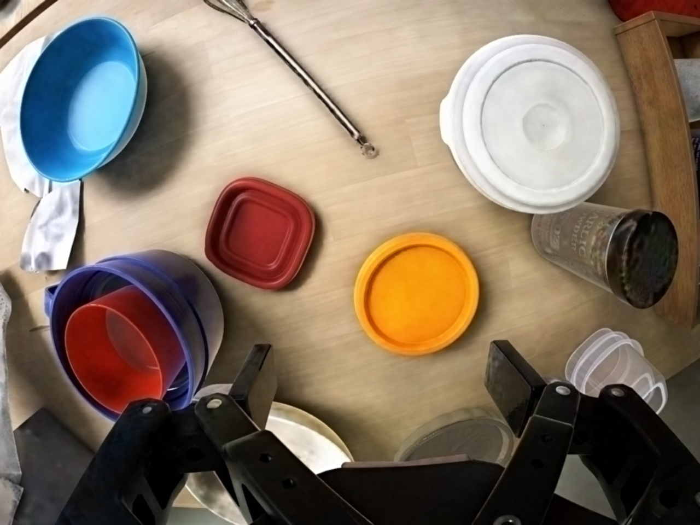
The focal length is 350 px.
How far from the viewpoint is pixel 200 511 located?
0.306 meters

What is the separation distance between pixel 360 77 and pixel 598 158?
0.495ft

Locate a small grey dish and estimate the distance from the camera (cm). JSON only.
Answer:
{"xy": [490, 437], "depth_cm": 26.2}

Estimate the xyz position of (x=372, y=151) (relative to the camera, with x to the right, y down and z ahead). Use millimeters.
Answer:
(14, -70, 214)

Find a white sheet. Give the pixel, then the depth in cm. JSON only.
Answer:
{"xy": [62, 221], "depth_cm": 21.4}

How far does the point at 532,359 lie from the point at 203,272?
0.265 m

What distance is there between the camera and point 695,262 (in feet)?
0.610

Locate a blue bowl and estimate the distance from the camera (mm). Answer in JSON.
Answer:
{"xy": [97, 97], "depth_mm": 197}

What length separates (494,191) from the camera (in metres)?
0.163

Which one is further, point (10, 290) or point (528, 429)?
point (10, 290)

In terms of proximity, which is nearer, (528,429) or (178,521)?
(528,429)

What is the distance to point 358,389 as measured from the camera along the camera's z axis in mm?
257

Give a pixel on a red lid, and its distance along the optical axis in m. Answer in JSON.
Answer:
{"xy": [247, 217], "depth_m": 0.221}

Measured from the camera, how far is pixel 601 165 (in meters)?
0.135

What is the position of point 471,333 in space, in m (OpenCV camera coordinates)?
(0.090, 0.053, 0.248)

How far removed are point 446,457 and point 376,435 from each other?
22.0 cm

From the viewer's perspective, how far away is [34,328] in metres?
0.245

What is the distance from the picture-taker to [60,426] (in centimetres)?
26.7

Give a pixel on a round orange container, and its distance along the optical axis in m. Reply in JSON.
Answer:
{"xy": [405, 272], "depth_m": 0.209}

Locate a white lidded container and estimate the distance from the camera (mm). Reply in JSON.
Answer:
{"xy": [520, 105], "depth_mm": 137}

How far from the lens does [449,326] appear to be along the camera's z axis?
21.8 cm

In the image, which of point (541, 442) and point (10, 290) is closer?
point (541, 442)

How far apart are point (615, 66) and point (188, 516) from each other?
611 mm
